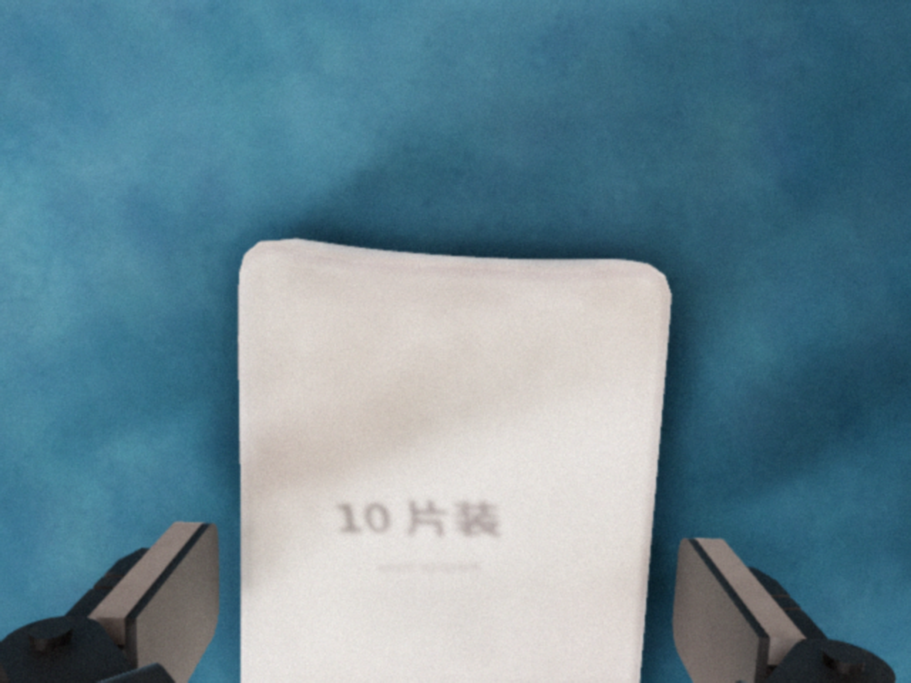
Q1. Can you confirm the jaws are lined up with the spot at pixel (675, 164) to within 2 inches? Return a boolean.
A1. False

Q2. Give the lateral move that would center the gripper on the spot at pixel (7, 283). (Unit: inches)
A2. Left by 3.6 inches.

Q3. How far apart are the jaw tips and the spot at pixel (850, 93), in inches?
A3. 4.8 inches.

Q4. What is the depth value of the spot at pixel (675, 164), in inches?
A4. 6.1 inches.

Q5. Project the fingertip-to-spot at pixel (7, 283) vector onto the approach axis: how long is it, in inches?
A5. 0.7 inches.

